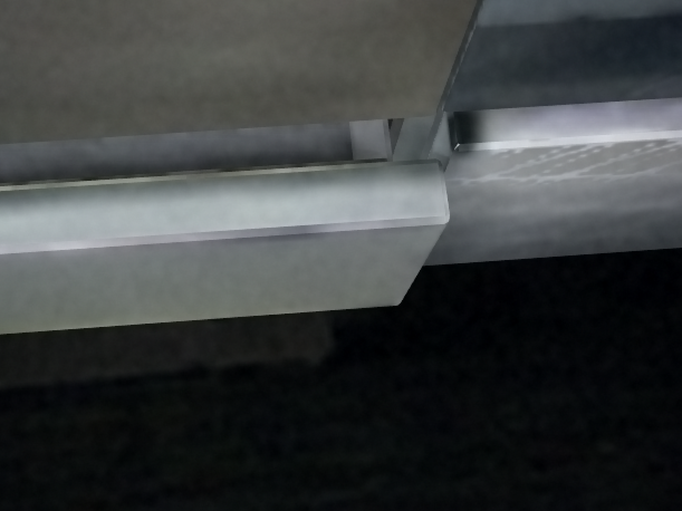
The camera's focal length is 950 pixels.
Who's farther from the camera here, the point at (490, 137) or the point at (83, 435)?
the point at (83, 435)

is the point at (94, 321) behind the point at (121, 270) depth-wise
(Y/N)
Y

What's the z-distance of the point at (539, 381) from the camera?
about 58.2cm

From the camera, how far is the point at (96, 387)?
about 56.3cm

